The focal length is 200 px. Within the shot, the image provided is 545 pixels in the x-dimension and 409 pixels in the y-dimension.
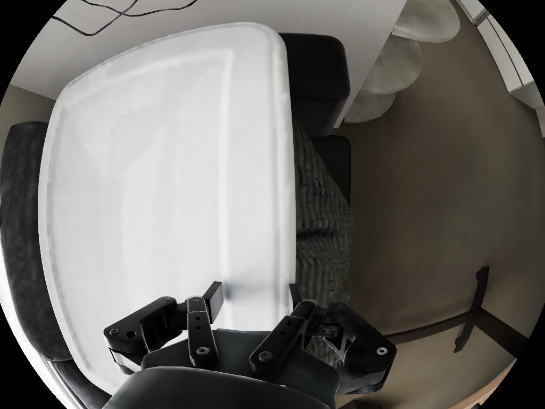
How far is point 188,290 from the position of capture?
0.551 feet

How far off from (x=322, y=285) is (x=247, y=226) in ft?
0.470

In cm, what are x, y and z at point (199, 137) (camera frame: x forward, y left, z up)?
(16.7, 6.6, 6.2)

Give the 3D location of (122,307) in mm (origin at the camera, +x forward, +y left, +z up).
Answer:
(177, 188, -128)

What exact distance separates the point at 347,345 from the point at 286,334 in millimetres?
39

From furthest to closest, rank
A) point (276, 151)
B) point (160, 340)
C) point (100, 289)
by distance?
point (100, 289)
point (276, 151)
point (160, 340)

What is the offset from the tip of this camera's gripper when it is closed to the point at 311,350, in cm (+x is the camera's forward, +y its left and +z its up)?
(8.0, -7.4, -14.4)

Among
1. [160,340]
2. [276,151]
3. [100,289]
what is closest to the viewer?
[160,340]

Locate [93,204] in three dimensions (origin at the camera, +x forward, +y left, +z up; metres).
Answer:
(0.178, 0.222, 0.000)

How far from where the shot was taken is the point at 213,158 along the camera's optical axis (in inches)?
6.46

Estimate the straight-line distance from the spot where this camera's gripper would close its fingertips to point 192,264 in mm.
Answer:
63

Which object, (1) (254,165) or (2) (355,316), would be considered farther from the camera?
(1) (254,165)

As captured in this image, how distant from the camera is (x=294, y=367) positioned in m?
0.060

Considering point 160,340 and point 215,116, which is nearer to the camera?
point 160,340

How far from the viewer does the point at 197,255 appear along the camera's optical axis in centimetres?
16.6

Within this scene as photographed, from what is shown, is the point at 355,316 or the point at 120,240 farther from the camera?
the point at 120,240

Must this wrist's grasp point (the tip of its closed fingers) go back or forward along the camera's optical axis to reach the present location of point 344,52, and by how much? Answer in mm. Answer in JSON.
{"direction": "forward", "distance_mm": 72}

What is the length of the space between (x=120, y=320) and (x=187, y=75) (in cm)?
22.1

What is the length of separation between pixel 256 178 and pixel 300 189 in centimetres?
11.4

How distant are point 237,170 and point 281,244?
69 millimetres

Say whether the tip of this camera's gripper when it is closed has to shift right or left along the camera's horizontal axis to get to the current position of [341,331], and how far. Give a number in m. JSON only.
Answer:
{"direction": "right", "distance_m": 0.060}

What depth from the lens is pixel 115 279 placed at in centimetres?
17.7

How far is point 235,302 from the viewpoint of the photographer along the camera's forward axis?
0.154 m

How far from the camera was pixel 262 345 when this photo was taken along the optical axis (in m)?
0.068

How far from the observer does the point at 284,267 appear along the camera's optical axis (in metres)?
0.154

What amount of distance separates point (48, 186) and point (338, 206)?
0.456 m

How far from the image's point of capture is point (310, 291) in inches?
8.91
